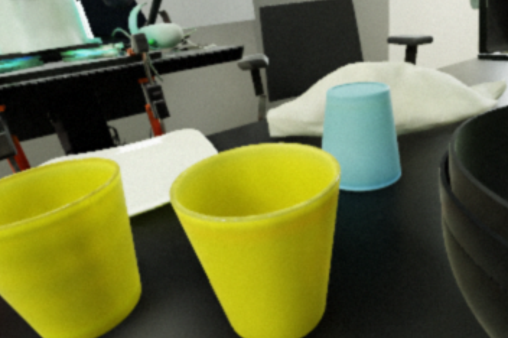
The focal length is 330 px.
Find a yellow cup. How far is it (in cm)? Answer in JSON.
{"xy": [254, 198], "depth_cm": 19.4}
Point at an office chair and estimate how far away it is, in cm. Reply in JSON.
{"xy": [326, 41], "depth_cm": 147.2}
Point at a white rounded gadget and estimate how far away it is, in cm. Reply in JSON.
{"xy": [156, 38], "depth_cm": 65.9}
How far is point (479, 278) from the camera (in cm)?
11.5
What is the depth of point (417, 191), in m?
0.281
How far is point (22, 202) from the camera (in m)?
0.191
